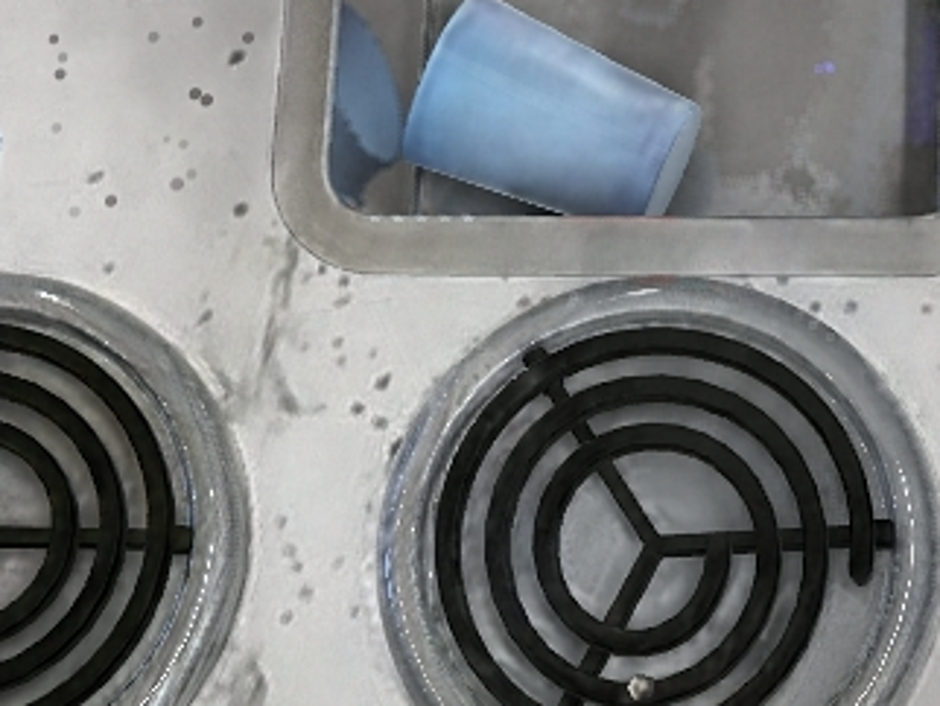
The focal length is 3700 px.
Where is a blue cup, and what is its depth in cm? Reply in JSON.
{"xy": [634, 150], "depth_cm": 93.6}
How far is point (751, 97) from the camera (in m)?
0.98
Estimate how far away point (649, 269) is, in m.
0.90
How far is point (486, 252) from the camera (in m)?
0.90
